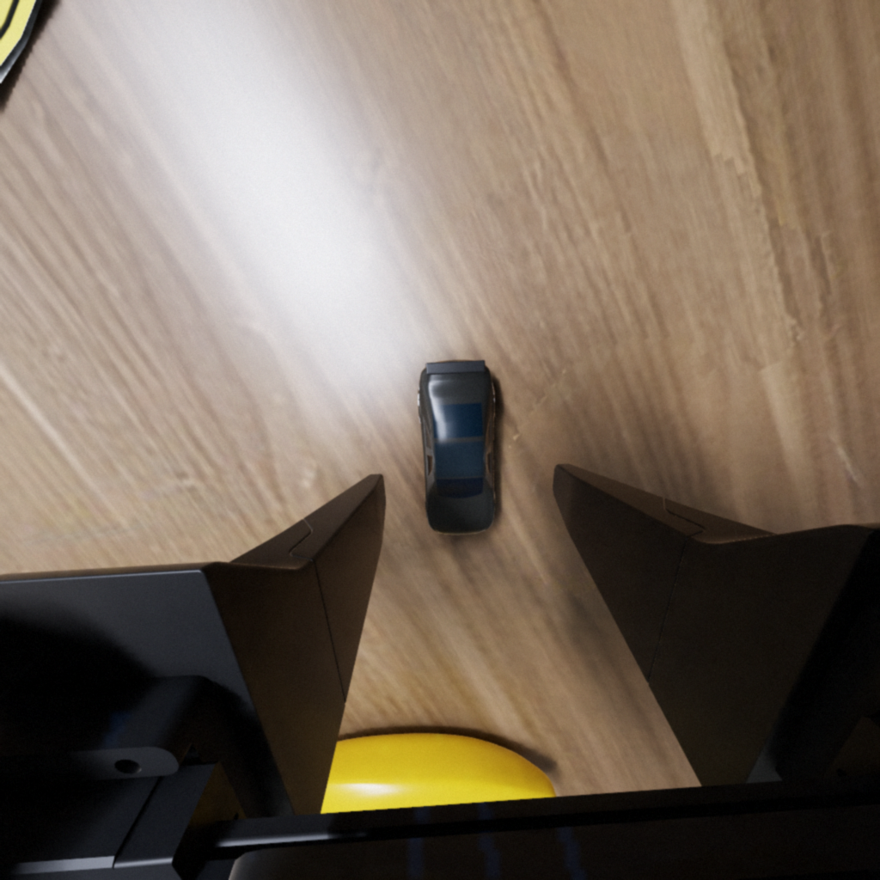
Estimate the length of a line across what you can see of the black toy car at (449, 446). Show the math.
Physical size ≈ 2.7 cm
Edge pixels: (422, 447), (493, 446)
Size in pixels = sqrt((493 - 422)^2 + (447 - 446)^2) = 71 px
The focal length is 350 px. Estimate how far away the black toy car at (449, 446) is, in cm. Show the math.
Distance = focal length * physical size / size in pixels = 350 * 2.7 / 71 = 13.3 cm
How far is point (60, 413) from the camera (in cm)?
14.6
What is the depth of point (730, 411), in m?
0.143
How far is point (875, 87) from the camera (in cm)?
11.5
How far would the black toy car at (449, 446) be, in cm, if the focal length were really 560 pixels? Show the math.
Distance = focal length * physical size / size in pixels = 560 * 2.7 / 71 = 21.3 cm
